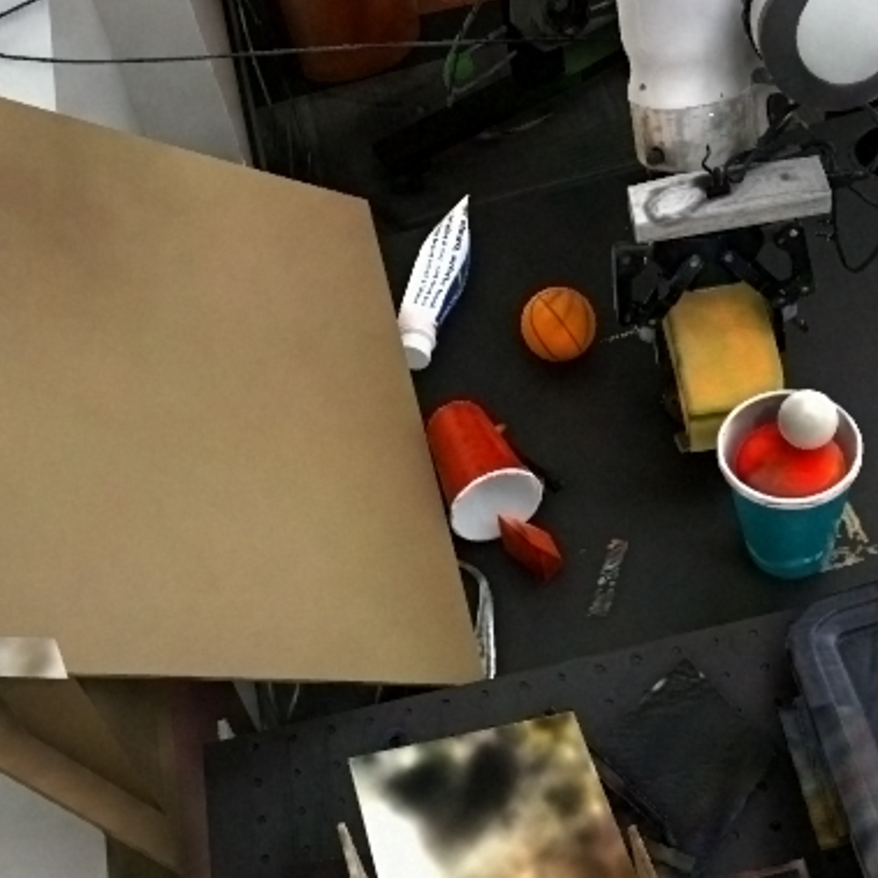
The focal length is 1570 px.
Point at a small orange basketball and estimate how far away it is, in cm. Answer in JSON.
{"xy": [557, 318], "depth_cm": 125.5}
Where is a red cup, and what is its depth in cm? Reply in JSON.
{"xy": [503, 478], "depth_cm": 120.9}
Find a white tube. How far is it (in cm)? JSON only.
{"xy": [420, 302], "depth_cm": 131.9}
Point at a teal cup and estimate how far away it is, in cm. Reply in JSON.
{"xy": [784, 545], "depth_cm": 108.0}
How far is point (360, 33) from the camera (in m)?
2.724
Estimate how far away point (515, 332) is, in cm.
132.7
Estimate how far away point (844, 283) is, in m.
1.308
